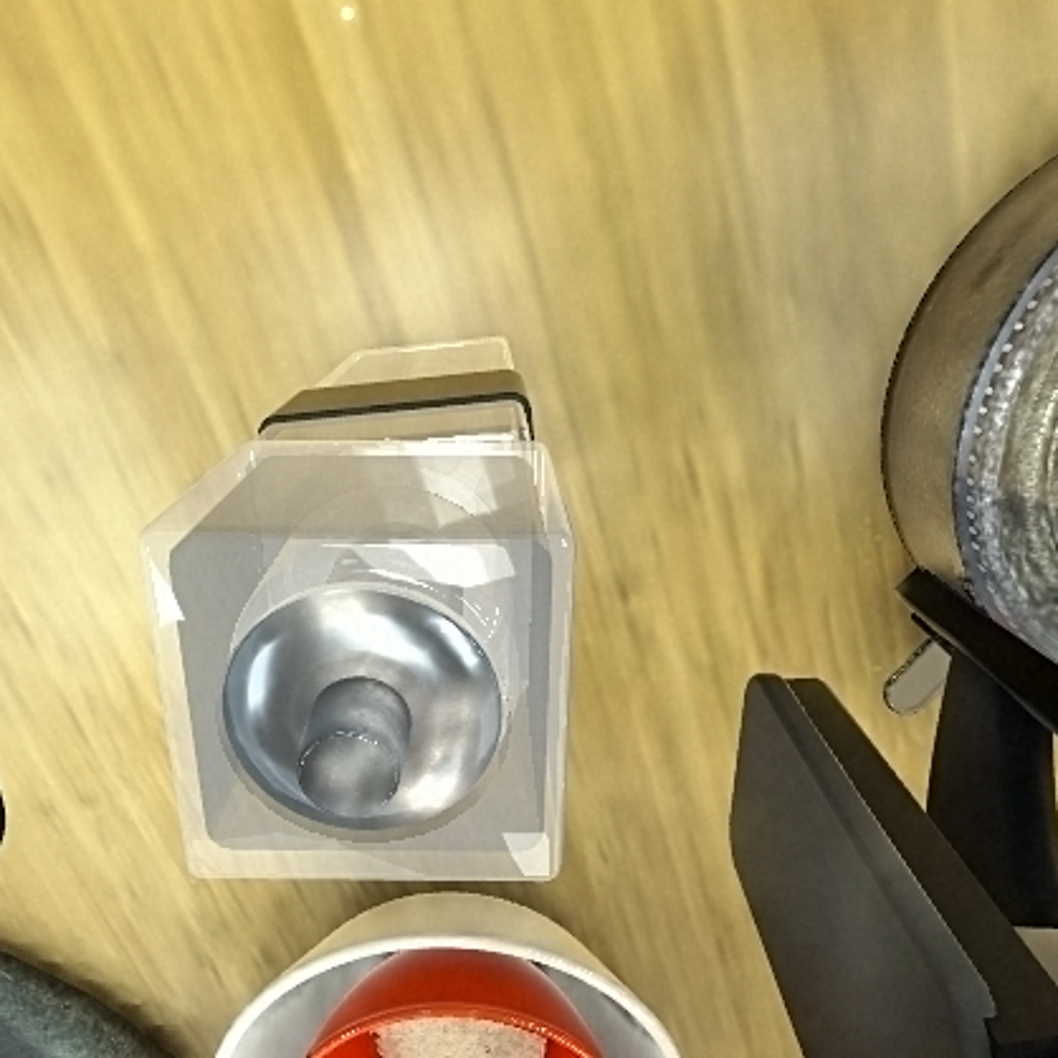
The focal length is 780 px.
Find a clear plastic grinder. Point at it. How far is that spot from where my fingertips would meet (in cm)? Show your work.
Where the fingertips would meet: pixel (373, 710), depth ≈ 8.8 cm
Clear plastic grinder: pixel (429, 547), depth ≈ 7.8 cm
Forward = object depth - fingertip depth = 7.8 - 8.8 = -1.0 cm
Right of the fingertips ≈ 0.7 cm
Down from the fingertips ≈ -1.9 cm
Distance = √(forward² + right² + down²) = √((-1.0)² + 0.7² + (-1.9)²) = 2.3 cm
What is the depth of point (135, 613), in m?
0.25
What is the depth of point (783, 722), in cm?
6.6
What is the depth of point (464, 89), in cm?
20.0
